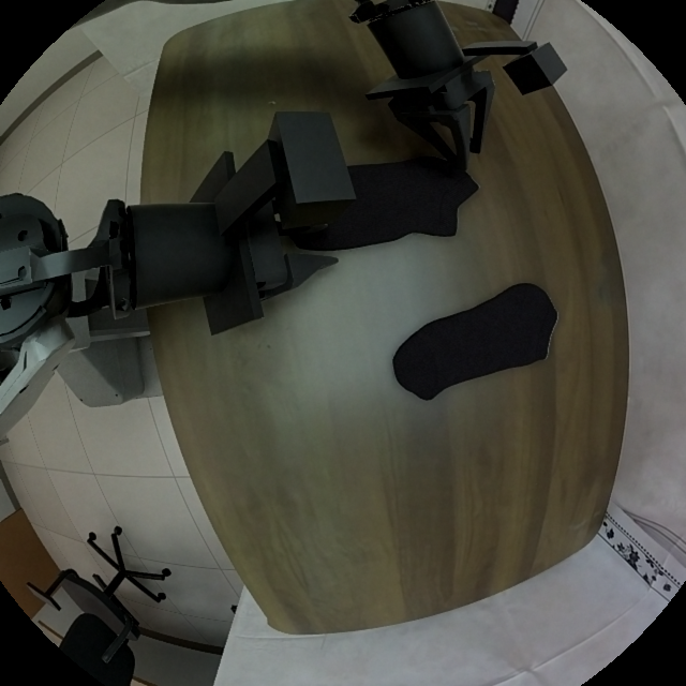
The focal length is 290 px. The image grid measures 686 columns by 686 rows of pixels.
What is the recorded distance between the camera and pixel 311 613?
289 mm

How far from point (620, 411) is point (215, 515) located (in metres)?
0.570

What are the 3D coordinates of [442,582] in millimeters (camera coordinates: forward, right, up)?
(290, 140, -339)

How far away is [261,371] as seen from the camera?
25.7 centimetres

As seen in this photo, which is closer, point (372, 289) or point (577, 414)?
point (372, 289)

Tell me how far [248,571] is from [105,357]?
2.148ft

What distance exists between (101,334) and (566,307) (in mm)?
768

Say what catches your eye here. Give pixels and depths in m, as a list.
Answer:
- dark sock (481, 341): 0.256 m

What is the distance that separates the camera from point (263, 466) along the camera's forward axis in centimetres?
26.5

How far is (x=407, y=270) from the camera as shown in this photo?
9.98 inches

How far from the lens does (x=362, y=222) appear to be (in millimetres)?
243

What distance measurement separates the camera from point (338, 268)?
9.90 inches

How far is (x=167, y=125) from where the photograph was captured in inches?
9.02

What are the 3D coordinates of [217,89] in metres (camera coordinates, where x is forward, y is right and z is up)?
(0.227, -0.152, 0.306)

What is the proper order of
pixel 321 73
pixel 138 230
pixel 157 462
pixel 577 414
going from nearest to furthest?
pixel 138 230, pixel 321 73, pixel 577 414, pixel 157 462

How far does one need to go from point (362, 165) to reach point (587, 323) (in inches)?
12.60

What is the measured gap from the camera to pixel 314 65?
229mm

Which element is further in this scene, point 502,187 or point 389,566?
point 389,566
